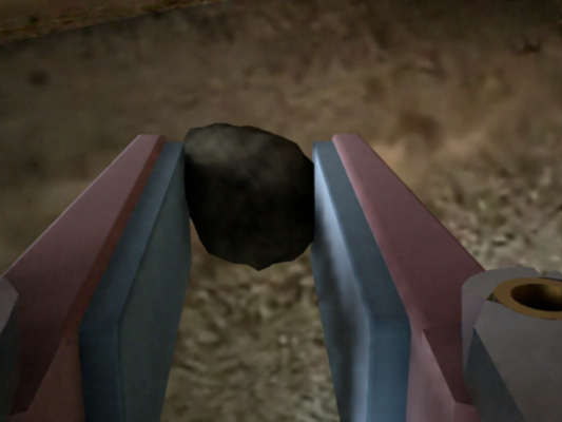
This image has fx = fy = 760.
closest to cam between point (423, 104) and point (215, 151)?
point (215, 151)
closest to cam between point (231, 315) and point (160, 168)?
point (160, 168)
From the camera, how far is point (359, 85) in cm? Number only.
27.3
